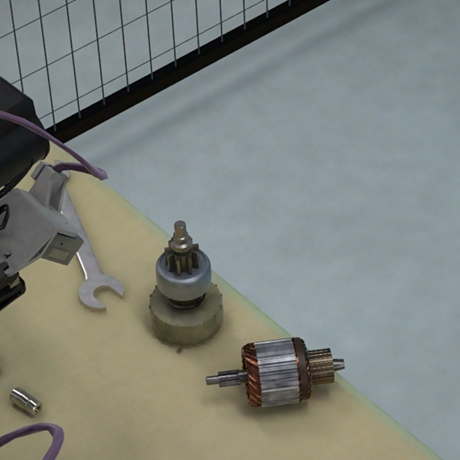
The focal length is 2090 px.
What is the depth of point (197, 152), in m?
2.991
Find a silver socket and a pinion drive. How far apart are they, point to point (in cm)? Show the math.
Silver socket: at (18, 397), depth ~ 167.4 cm
Pinion drive: at (173, 310), depth ~ 171.2 cm
Offset in the image plane ~ 14.1 cm
Depth offset = 171.2 - 167.4 = 3.8 cm
Total distance = sqrt(offset in the image plane**2 + depth offset**2) = sqrt(14.1**2 + 3.8**2) = 14.6 cm
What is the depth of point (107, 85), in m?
3.100
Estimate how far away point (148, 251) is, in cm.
179.8
